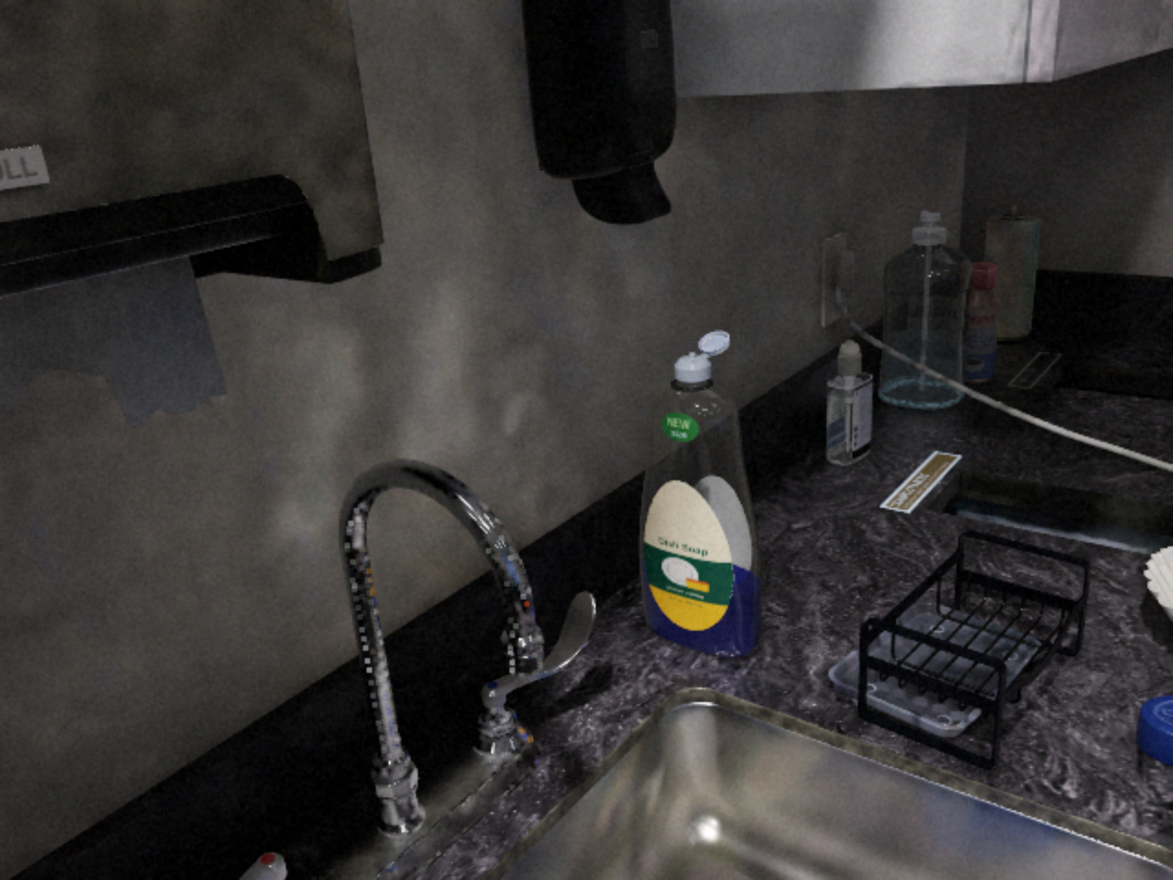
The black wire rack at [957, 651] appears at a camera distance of 70.7 centimeters.
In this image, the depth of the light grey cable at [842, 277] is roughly 131.7 centimeters.
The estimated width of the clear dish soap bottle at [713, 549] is 10.1 centimeters.
